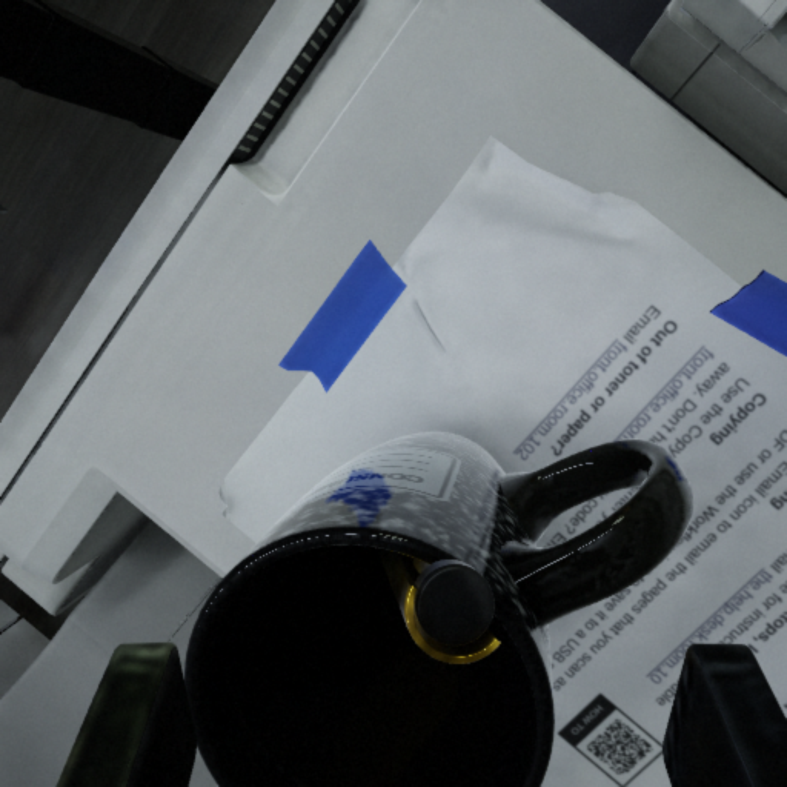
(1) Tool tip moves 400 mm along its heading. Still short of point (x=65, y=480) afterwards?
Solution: No.
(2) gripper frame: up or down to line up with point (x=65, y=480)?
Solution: Down.
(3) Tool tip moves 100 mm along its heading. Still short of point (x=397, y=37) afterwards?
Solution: Yes.
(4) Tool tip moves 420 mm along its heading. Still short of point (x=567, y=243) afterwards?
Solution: No.
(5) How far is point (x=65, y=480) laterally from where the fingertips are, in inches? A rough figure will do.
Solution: 6 in to the left.
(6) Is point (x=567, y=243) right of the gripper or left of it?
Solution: Right.
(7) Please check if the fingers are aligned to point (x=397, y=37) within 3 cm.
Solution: No.
